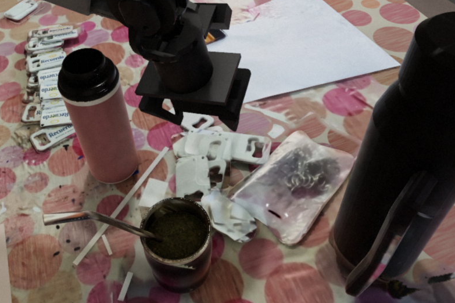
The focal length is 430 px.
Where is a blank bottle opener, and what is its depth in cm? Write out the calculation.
Location: (193, 180)
Endpoints: (175, 177), (209, 175)
Size in pixels = √((209 − 175)² + (177 − 175)²) = 34 px
Physical size ≈ 5.0 cm
Depth = focal length × physical size ÷ size in pixels = 430 × 5.0 ÷ 34 = 63.2 cm
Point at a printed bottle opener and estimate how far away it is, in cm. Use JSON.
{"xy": [68, 131], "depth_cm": 70.9}
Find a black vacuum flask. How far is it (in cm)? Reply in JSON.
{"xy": [402, 206], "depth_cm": 32.2}
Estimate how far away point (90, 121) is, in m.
0.534
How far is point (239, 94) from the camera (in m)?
0.452
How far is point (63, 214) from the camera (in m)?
0.403
